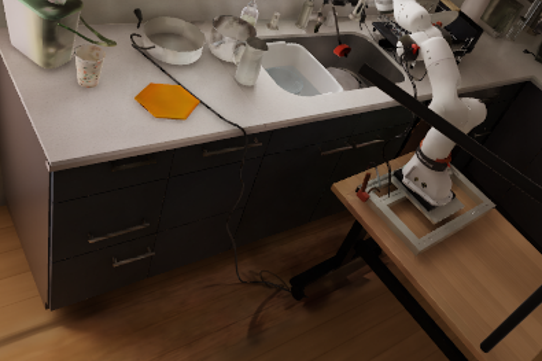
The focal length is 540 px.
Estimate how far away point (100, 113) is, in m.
1.636
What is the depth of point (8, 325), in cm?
197.2
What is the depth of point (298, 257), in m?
2.668
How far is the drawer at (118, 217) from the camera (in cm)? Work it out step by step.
Actual span ~ 35.8 cm
Edge pixels: (50, 231), (161, 209)
Span in the image = sqrt((161 - 50)**2 + (231 - 209)**2) = 113 px
Depth = focal length * actual span / span in the image = 540 * 35.8 / 113 = 171.1 cm
